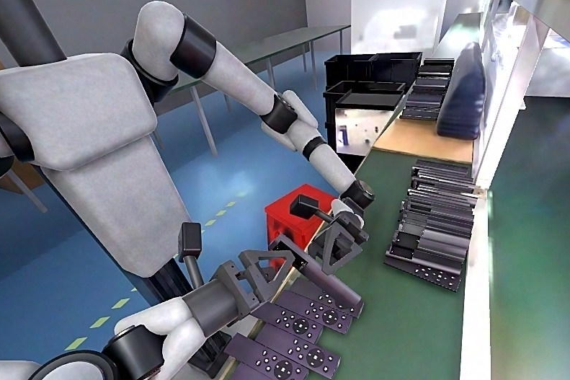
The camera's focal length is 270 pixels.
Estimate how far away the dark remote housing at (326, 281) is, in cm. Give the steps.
Actual span ≈ 16.9 cm
Opposite edges: (273, 239), (356, 304)
Apparent span = sqrt((356 - 273)^2 + (304 - 239)^2) = 105 px
Distance from the camera = focal length * actual span / apparent span = 270 * 16.9 / 105 = 43.5 cm
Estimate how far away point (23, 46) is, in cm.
37.1
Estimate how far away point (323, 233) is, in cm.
47.8
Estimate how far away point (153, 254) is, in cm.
59.4
